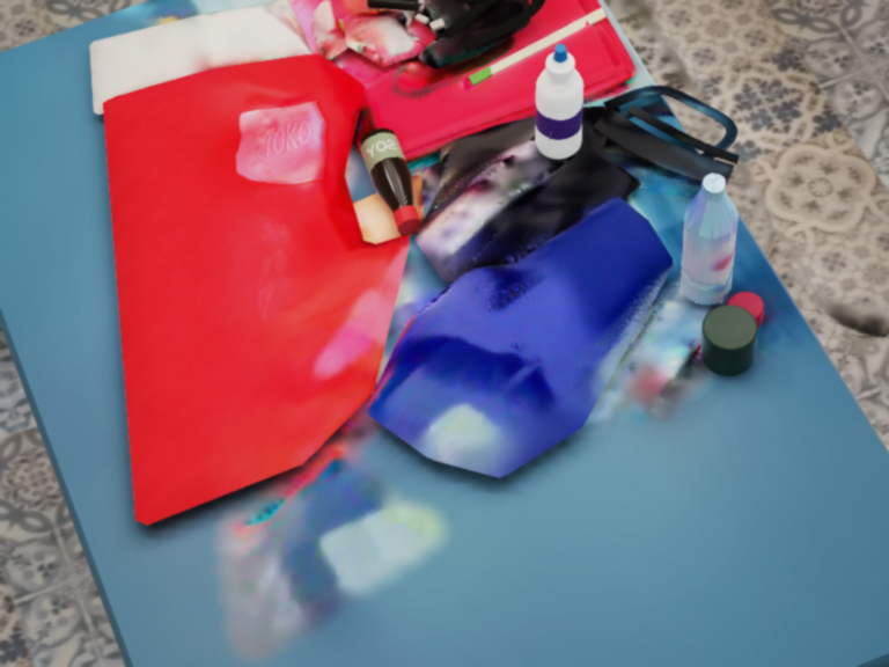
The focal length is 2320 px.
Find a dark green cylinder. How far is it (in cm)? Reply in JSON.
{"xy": [726, 334], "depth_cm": 277.3}
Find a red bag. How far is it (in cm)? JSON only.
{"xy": [197, 200], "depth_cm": 294.8}
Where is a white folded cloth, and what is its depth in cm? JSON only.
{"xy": [267, 26], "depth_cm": 313.8}
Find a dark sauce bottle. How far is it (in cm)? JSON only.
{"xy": [380, 148], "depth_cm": 298.6}
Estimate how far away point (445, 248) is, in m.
2.90
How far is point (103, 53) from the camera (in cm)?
313.4
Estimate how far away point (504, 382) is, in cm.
276.7
